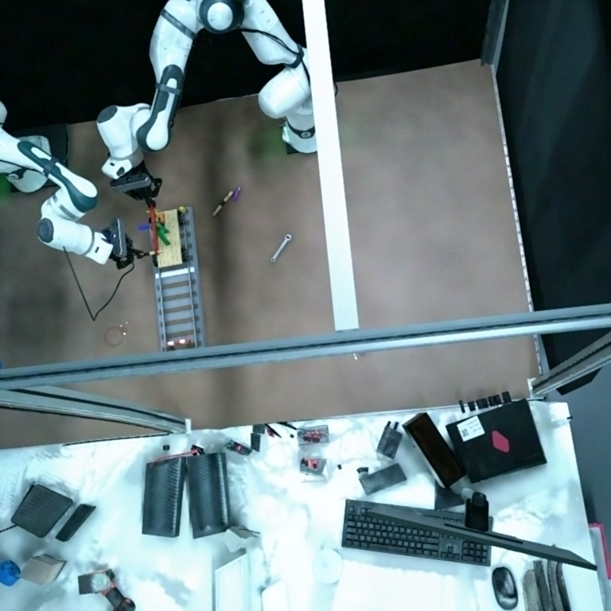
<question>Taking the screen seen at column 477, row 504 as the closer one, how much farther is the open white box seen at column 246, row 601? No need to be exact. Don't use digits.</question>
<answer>Twenty-nine centimetres.</answer>
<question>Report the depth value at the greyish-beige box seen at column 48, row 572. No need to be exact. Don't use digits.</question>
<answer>Two hundred thirteen centimetres.</answer>
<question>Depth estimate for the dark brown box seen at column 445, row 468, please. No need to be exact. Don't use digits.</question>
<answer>Two hundred five centimetres.</answer>
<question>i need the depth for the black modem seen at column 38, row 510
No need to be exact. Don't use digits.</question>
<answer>Two hundred twenty-three centimetres.</answer>
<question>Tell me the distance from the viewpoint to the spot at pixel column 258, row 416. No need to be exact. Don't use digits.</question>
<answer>Two hundred twenty-four centimetres.</answer>
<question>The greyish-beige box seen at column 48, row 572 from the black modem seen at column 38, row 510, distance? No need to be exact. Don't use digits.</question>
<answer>Twenty-one centimetres.</answer>
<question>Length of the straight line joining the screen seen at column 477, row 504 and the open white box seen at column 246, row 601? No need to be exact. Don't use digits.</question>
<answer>Seventy-nine centimetres.</answer>
